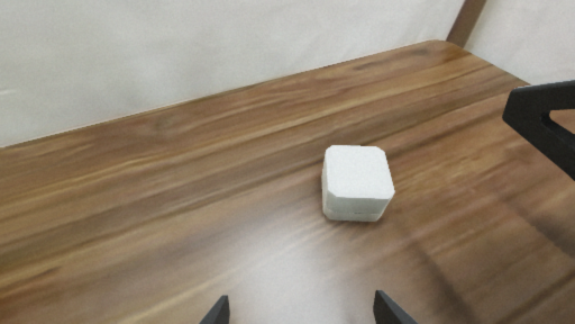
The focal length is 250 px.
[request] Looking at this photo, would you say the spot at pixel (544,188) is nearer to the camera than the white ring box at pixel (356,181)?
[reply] no
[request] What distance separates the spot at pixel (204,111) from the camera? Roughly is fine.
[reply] about 30 cm
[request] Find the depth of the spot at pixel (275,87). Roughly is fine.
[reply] about 34 cm
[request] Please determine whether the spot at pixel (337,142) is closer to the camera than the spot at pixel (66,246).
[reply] no
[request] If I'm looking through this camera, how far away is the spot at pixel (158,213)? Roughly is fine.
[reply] about 22 cm
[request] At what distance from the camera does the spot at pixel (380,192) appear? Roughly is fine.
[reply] about 18 cm
